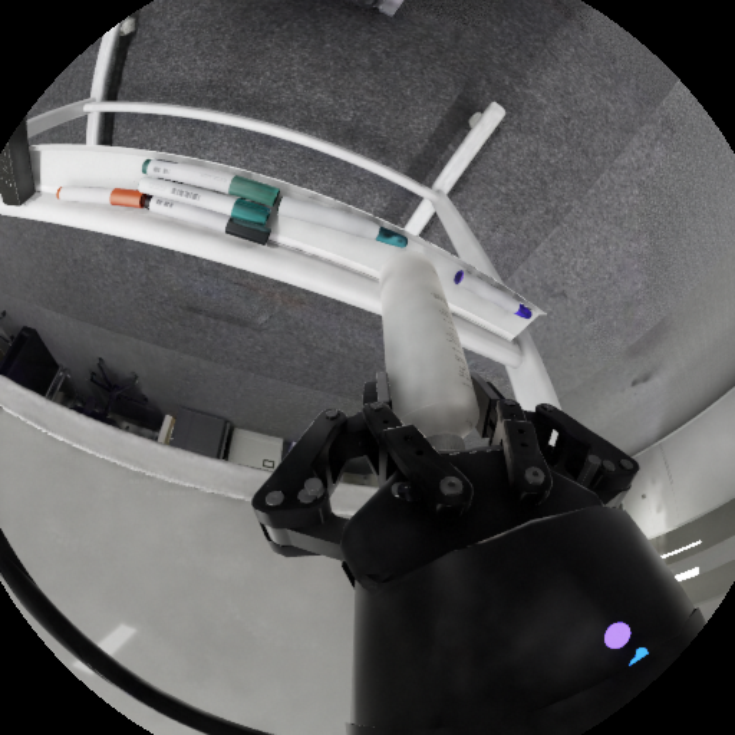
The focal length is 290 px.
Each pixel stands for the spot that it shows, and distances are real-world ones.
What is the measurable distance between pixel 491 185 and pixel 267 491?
1143 mm

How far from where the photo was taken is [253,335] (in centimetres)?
145.7

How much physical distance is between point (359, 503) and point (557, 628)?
5.70 inches

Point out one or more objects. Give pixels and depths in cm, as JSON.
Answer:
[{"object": "blue marker", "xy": [461, 280], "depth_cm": 28.1}, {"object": "white spray bottle", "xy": [414, 287], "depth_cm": 18.4}, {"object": "green marker", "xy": [224, 180], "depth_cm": 19.0}, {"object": "dark capped marker", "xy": [198, 214], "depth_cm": 21.1}]

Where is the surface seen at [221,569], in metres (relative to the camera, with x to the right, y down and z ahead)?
(-0.070, 0.097, 0.105)

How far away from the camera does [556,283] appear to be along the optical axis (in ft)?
3.884

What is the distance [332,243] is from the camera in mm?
265

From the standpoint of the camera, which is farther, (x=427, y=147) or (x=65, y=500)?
(x=427, y=147)

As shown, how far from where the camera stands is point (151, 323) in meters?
1.339

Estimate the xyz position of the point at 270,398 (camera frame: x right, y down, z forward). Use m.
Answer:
(-0.674, 0.215, 1.956)

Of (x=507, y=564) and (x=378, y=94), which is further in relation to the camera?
(x=378, y=94)

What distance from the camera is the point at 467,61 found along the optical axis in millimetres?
495

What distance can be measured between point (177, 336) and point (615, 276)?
2442mm

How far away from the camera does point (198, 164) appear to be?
0.184 metres

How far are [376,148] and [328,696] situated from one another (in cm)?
112.0

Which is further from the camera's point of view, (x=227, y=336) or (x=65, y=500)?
(x=227, y=336)

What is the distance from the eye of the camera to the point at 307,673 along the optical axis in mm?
87

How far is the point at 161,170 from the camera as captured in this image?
168mm
